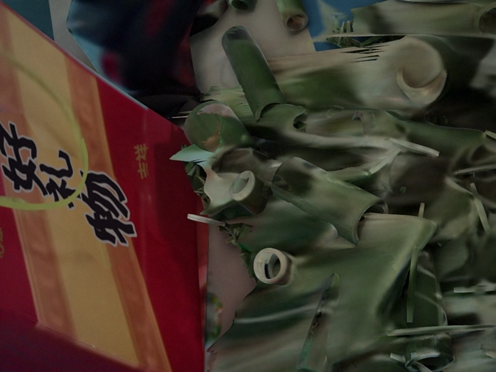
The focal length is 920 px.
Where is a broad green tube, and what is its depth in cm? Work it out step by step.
Pixel: (302, 178)
Edge pixels: (317, 218), (339, 180)
Apparent size = √((339 - 317)² + (218 - 180)²) = 44 px
Real size ≈ 2.5 cm
Depth = focal length × real size / apparent size = 920 × 2.5 / 44 = 52.3 cm
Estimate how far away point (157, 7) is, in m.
0.683
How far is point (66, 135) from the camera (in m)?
0.560
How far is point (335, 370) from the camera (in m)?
0.503
